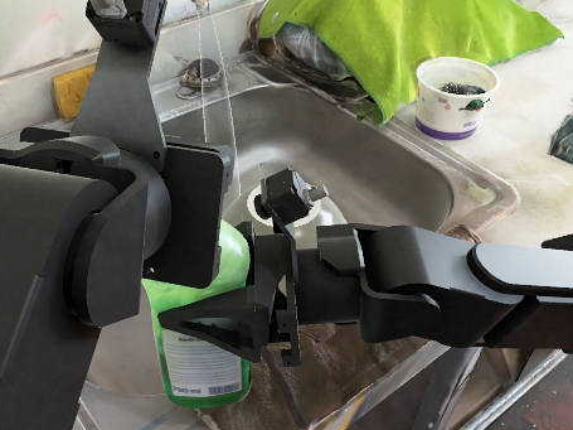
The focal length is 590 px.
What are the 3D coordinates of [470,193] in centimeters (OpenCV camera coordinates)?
(24.7, -2.8, 81.3)

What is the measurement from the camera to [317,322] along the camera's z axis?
0.431 meters

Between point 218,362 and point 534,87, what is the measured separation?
79.5 cm

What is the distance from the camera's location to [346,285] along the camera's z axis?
0.416 meters

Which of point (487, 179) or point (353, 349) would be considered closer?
point (353, 349)

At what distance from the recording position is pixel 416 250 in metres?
0.427

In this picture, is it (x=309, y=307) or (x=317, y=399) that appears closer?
(x=309, y=307)

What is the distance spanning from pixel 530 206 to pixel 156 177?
64.6 centimetres

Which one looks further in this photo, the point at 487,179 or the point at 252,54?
the point at 252,54

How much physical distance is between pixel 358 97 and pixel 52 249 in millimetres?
830

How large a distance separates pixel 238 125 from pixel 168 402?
578mm

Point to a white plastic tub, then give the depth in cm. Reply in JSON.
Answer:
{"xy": [433, 106], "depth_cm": 86.2}

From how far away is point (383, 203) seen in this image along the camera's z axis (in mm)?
957

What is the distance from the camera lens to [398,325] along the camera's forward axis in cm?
42.1

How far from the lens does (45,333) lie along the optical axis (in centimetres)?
17.3

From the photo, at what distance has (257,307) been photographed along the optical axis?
39.2 centimetres

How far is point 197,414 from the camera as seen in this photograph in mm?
547

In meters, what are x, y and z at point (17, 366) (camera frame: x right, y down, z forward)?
(-0.075, 0.042, 0.160)
